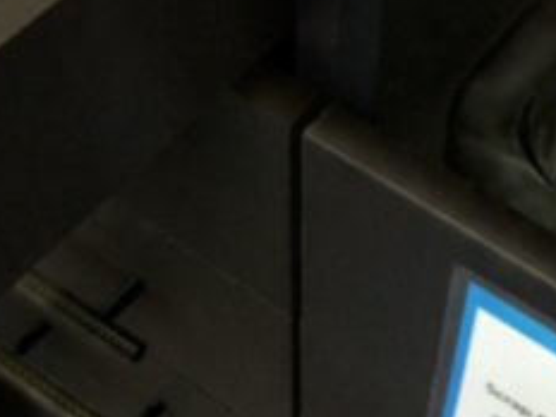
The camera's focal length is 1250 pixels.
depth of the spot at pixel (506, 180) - 47 cm
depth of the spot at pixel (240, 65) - 46 cm
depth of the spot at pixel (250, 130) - 49 cm
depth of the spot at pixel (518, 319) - 45 cm
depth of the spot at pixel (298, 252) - 54 cm
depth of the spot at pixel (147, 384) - 78 cm
